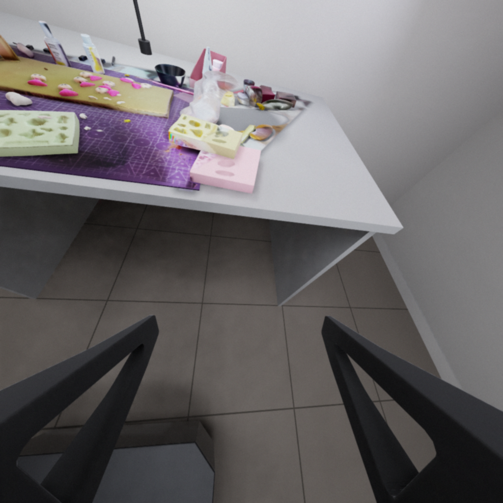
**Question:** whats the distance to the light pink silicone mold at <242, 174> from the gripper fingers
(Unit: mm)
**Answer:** The light pink silicone mold at <242, 174> sits 295 millimetres from the gripper's fingertips.

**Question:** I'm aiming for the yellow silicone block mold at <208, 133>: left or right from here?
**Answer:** To bring the tool in line with the yellow silicone block mold at <208, 133>, nudge it left.

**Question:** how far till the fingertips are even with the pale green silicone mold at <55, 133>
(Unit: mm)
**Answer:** Looking down the gripper's axis, the fingertips are behind the pale green silicone mold at <55, 133> by 274 millimetres.

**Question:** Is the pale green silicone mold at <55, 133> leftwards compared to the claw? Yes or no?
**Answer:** Yes.

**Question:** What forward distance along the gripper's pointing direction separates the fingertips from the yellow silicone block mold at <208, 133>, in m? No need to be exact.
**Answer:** Counting only the direction the gripper points, the yellow silicone block mold at <208, 133> is ahead of the jaw tips by 0.33 metres.

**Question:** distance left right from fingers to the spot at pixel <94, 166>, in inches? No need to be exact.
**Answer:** The lateral move that lines the hand up with the spot at pixel <94, 166> is 10 inches left.

